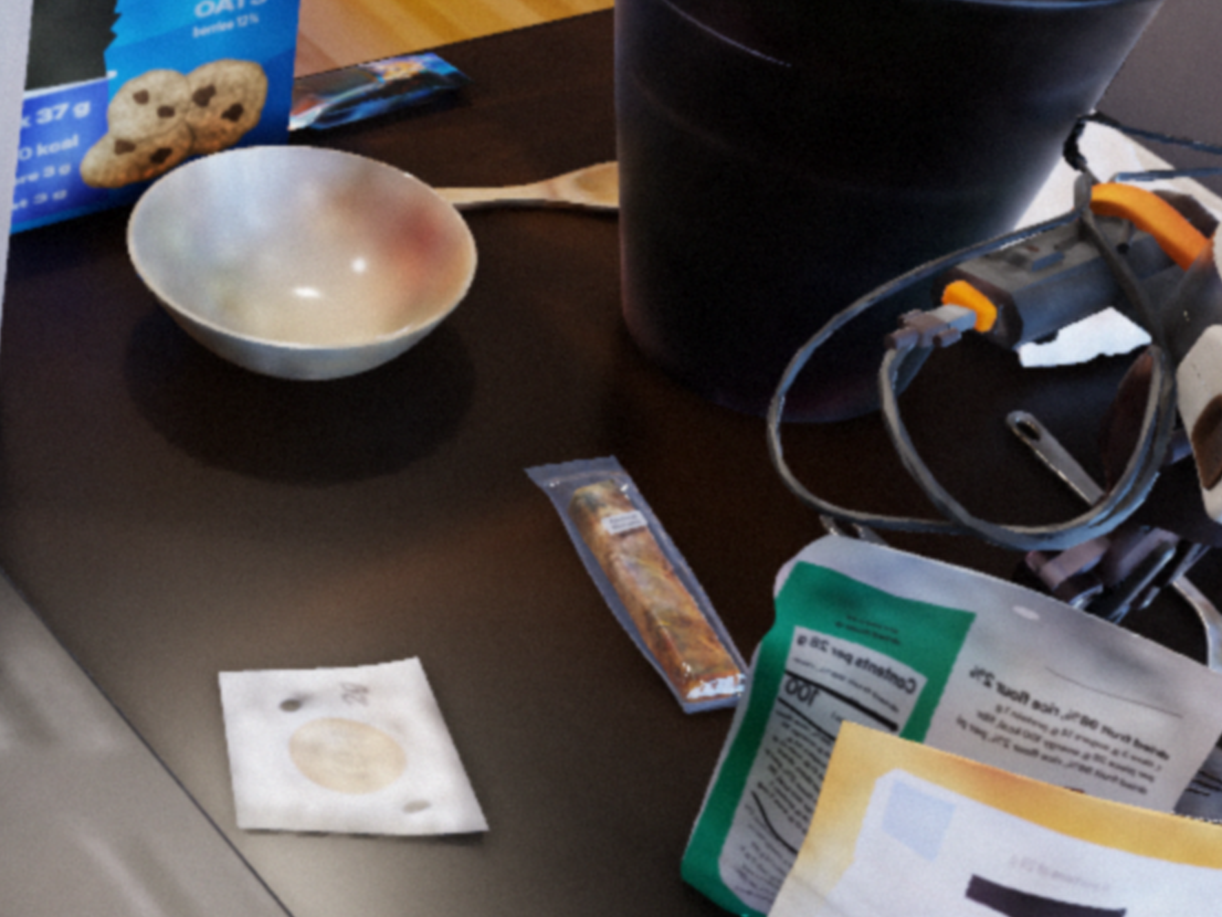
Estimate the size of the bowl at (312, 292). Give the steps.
Actual span ≈ 16.2 cm
Opposite edges: (133, 262), (474, 262)
Span in the image = 474 − 133 = 341 px
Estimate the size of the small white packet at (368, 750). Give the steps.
Actual span ≈ 8.8 cm
Opposite edges: (229, 760), (454, 744)
Span in the image = √((454 − 229)² + (760 − 744)²) = 226 px
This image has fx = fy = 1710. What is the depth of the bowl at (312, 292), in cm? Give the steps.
Depth = focal length × actual span / span in the image = 1710 × 16.2 / 341 = 81.2 cm
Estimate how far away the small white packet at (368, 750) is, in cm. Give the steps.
Depth = focal length × actual span / span in the image = 1710 × 8.8 / 226 = 66.6 cm
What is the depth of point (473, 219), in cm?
97.1
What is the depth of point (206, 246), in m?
0.86
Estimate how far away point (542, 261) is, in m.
0.95
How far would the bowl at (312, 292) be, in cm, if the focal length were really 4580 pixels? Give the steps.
Depth = focal length × actual span / span in the image = 4580 × 16.2 / 341 = 217.6 cm
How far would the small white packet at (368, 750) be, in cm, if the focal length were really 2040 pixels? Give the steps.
Depth = focal length × actual span / span in the image = 2040 × 8.8 / 226 = 79.4 cm
